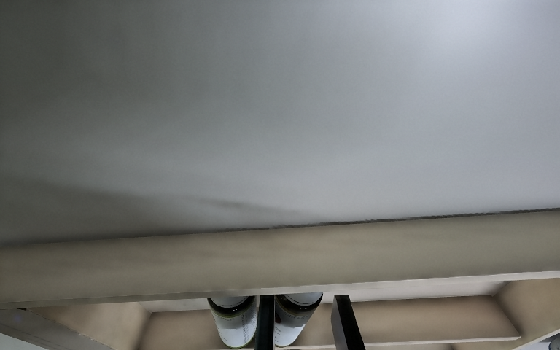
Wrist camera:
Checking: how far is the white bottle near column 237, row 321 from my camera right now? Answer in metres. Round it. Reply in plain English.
The white bottle near column 237, row 321 has a depth from the camera of 0.11 m.

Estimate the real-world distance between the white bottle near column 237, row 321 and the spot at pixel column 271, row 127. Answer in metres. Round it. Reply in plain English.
The distance from the white bottle near column 237, row 321 to the spot at pixel column 271, row 127 is 0.09 m.

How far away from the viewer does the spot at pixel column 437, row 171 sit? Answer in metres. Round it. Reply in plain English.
The z-distance from the camera to the spot at pixel column 437, row 171 is 0.08 m.

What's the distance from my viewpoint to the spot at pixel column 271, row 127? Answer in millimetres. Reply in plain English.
The distance between the lens and the spot at pixel column 271, row 127 is 70 mm.

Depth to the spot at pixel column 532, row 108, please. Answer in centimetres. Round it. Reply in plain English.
Relative to the camera, the spot at pixel column 532, row 108 sits at a depth of 7 cm.

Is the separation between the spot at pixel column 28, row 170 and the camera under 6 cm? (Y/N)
N

